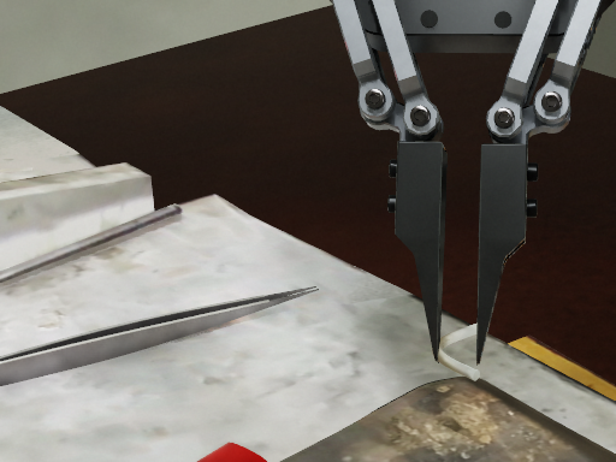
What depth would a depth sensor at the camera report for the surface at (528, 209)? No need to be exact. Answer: 15 in
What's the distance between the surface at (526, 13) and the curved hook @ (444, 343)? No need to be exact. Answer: 4 in
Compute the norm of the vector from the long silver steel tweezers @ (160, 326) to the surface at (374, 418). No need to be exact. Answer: 5 in
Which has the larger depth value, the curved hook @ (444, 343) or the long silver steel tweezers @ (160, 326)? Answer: the long silver steel tweezers
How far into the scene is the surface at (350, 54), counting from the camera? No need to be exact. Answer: 15 in
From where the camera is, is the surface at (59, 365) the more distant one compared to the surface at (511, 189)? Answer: yes
